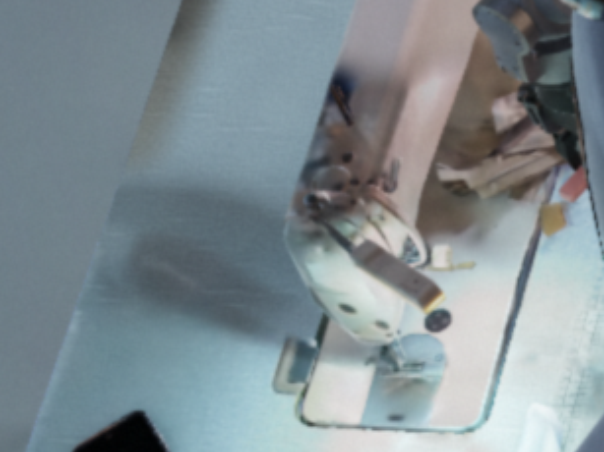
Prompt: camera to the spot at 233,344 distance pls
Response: 356 centimetres.

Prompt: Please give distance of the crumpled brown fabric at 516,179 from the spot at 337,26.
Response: 30 centimetres.

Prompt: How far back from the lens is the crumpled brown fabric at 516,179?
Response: 355 centimetres.

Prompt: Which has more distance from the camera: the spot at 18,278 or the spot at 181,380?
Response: The spot at 18,278.

